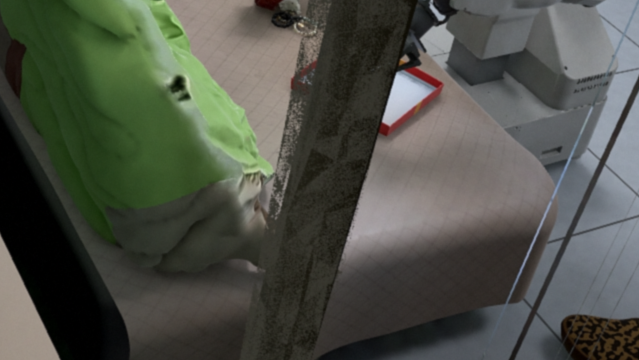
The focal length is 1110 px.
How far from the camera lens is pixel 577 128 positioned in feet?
10.109

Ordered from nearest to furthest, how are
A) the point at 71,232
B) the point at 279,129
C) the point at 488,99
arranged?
the point at 71,232 < the point at 279,129 < the point at 488,99

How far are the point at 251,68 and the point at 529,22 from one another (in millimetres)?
802

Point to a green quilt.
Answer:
(115, 32)

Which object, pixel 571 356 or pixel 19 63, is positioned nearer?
pixel 19 63

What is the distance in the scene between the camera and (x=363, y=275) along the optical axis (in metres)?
2.215

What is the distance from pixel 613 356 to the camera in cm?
255.0

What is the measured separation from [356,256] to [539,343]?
685 millimetres

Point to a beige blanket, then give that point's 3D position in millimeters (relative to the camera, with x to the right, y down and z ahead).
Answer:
[226, 226], at (-164, 82, 1956)

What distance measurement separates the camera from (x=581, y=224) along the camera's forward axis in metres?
3.029

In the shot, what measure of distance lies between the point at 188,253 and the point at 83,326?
326mm

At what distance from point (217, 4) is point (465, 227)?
93.7 cm

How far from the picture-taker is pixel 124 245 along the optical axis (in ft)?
6.544

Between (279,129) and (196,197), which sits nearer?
(196,197)

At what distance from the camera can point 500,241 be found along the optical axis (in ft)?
7.863

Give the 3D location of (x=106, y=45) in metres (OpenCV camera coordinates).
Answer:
(-0.361, -0.228, 1.877)

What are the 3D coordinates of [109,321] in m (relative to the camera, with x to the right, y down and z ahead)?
(-0.389, 0.262, 2.059)

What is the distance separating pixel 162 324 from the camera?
1.966 metres

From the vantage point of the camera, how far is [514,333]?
8.713ft
